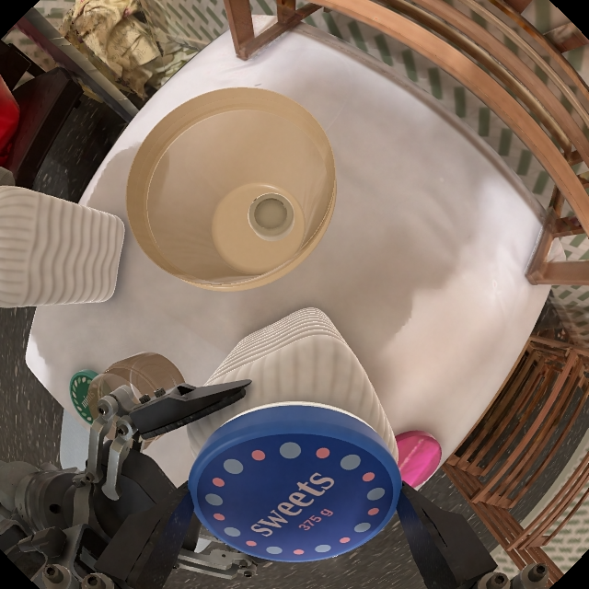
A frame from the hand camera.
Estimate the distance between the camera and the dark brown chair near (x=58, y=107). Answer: 33.4 centimeters
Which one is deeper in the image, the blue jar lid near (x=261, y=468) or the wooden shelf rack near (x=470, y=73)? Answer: the wooden shelf rack
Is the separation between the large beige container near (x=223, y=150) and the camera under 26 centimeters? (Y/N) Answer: Y
